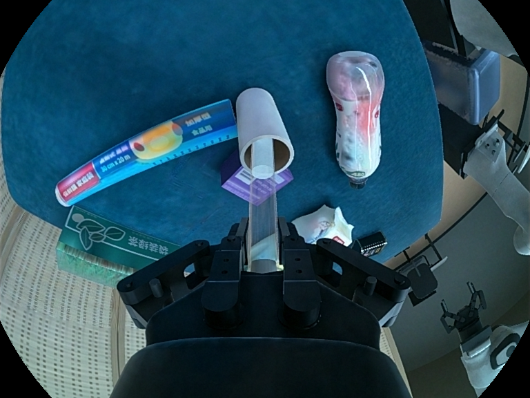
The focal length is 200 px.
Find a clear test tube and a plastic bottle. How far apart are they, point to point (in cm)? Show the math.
Clear test tube: pixel (258, 249), depth ~ 12.3 cm
Plastic bottle: pixel (355, 97), depth ~ 17.8 cm
Gap in the image plane ~ 17.0 cm
Depth gap = 17.8 - 12.3 = 5.5 cm
Distance = sqrt(gap in the image plane**2 + depth gap**2) = sqrt(17.0**2 + 5.5**2) = 17.9 cm
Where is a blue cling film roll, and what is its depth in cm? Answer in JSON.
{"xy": [134, 155], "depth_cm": 18.8}
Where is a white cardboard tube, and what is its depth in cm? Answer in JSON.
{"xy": [256, 122], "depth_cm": 15.8}
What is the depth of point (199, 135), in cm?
19.2
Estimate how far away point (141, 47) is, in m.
0.140
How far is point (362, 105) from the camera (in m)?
0.184
